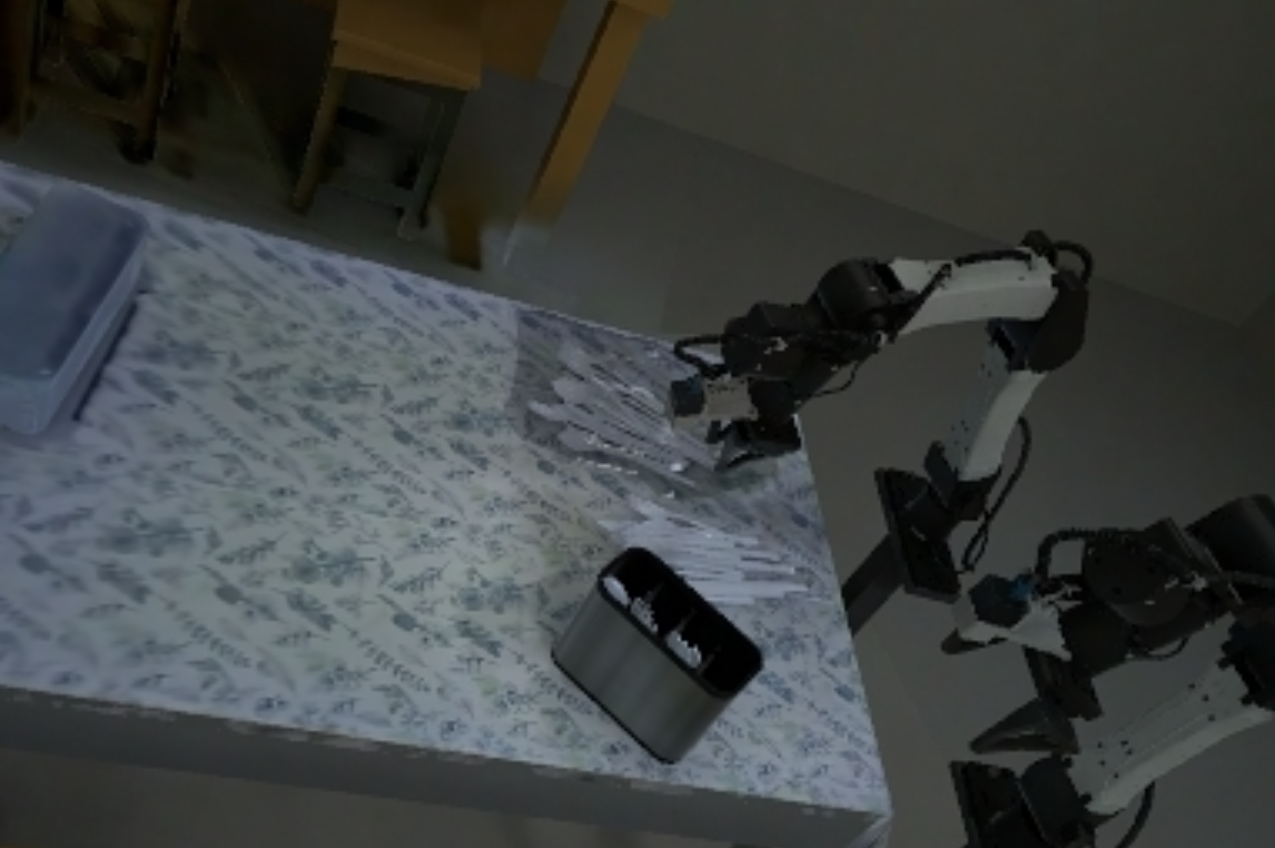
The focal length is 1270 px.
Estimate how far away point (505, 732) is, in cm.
122.7
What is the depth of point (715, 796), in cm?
129.6
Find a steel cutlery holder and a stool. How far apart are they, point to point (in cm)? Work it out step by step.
Steel cutlery holder: pixel (669, 706), depth ≈ 123.0 cm
Stool: pixel (382, 15), depth ≈ 255.8 cm
Gap across the image ≈ 133.8 cm
Depth gap = 255.8 - 123.0 = 132.8 cm
Straight-line distance = √(gap across the image² + depth gap²) = √(133.8² + 132.8²) = 188.5 cm
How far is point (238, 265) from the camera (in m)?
1.49
